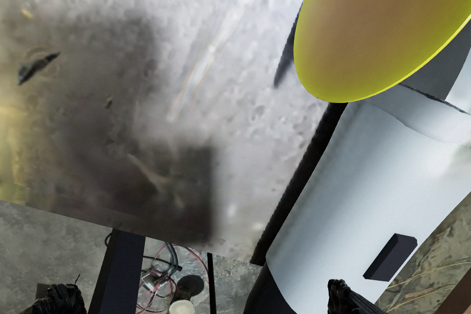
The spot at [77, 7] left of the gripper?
yes
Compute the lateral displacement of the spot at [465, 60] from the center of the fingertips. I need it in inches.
4.1 in to the right
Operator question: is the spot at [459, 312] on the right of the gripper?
yes
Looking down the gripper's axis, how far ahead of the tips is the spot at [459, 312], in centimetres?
13.9 cm
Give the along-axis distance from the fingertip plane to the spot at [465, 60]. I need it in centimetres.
6.2 cm
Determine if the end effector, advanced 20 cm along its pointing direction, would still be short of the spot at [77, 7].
no
